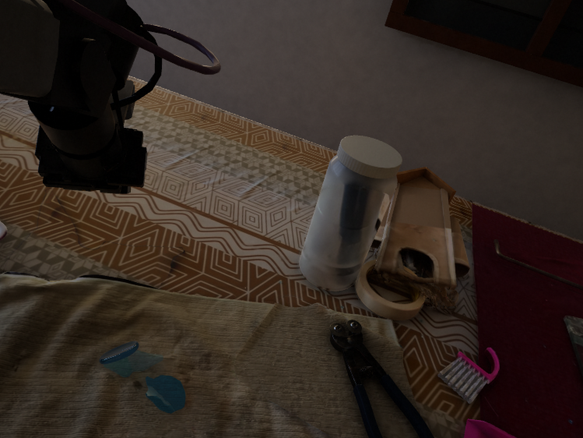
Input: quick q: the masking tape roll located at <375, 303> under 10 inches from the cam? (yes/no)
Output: No.
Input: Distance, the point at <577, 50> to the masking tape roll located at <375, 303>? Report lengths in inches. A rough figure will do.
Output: 66 inches.
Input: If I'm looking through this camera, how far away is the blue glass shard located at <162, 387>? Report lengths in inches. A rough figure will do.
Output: 18 inches.
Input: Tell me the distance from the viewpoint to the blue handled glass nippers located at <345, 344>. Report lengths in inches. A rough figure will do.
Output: 21 inches.
